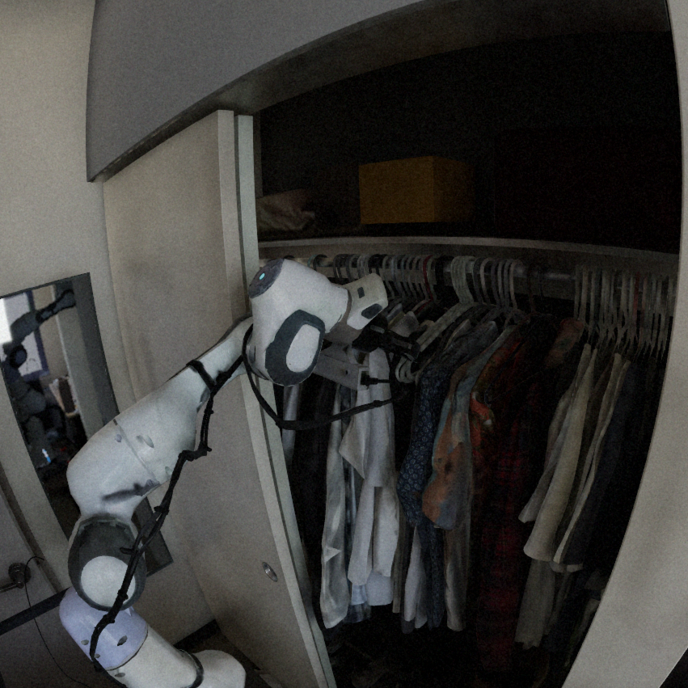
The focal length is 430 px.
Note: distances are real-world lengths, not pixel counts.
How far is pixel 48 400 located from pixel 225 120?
1081 mm

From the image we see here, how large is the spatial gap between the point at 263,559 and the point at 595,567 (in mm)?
812

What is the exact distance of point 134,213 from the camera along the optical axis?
1.053 meters

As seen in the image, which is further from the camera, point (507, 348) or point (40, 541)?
point (40, 541)

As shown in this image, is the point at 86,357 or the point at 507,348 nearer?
the point at 507,348

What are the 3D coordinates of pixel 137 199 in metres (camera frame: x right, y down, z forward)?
(-0.551, -0.385, 1.024)

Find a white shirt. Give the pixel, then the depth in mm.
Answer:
[386,534], 893 mm

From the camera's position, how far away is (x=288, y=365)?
23.67 inches

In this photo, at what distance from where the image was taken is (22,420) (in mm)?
1148

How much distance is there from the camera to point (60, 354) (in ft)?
4.051

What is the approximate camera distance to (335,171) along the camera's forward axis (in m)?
1.135

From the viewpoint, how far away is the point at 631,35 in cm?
68.5

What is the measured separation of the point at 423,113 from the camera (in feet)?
3.732

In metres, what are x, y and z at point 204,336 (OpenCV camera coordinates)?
(-0.296, -0.019, 0.894)

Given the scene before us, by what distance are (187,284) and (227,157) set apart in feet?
0.971

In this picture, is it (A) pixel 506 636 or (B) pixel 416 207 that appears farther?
(B) pixel 416 207

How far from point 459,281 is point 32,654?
1.849 metres

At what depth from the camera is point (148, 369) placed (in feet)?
4.045
